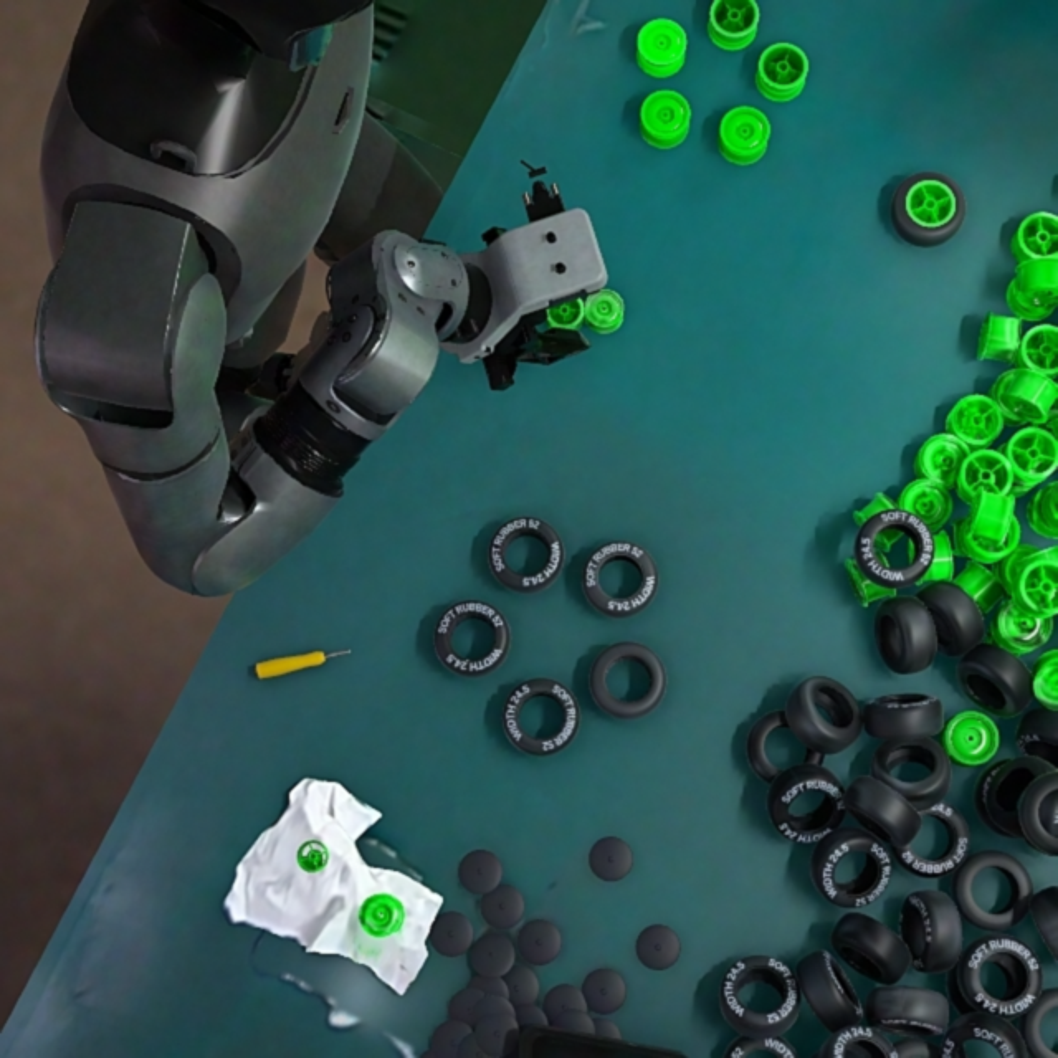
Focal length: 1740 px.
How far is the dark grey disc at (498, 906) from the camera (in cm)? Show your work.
True size ≈ 2.8 cm
Opposite edges: (479, 906), (524, 906)
Apparent size = 524 − 479 = 45 px
Depth = focal length × true size ÷ apparent size = 1740 × 2.8 ÷ 45 = 108.3 cm
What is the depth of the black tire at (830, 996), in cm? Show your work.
True size ≈ 4.9 cm
Opposite edges: (806, 954), (848, 1026)
Apparent size = √((848 − 806)² + (1026 − 954)²) = 83 px
Depth = focal length × true size ÷ apparent size = 1740 × 4.9 ÷ 83 = 102.7 cm
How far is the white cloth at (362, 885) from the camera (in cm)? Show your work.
True size ≈ 12.6 cm
Opposite edges: (254, 842), (435, 915)
Apparent size = √((435 − 254)² + (915 − 842)²) = 195 px
Depth = focal length × true size ÷ apparent size = 1740 × 12.6 ÷ 195 = 112.4 cm
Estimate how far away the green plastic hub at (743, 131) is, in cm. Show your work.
True size ≈ 3.9 cm
Opposite edges: (736, 163), (750, 107)
Apparent size = √((750 − 736)² + (163 − 107)²) = 58 px
Depth = focal length × true size ÷ apparent size = 1740 × 3.9 ÷ 58 = 117.0 cm
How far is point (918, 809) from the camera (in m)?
1.080
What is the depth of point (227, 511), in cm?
95.8
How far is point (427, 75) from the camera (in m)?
1.981
